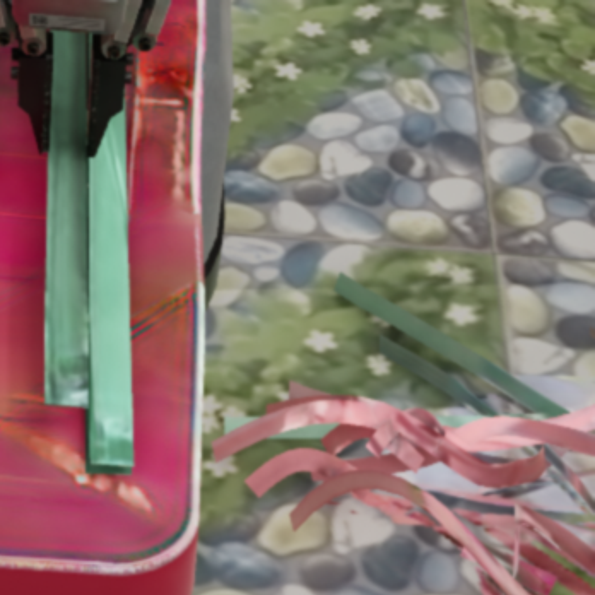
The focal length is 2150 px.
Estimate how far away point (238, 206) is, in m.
1.724
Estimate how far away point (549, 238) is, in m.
1.721
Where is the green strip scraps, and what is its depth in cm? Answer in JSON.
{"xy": [354, 289], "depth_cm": 164.3}
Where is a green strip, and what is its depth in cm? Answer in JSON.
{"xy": [106, 209], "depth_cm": 94.2}
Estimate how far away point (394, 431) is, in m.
1.441
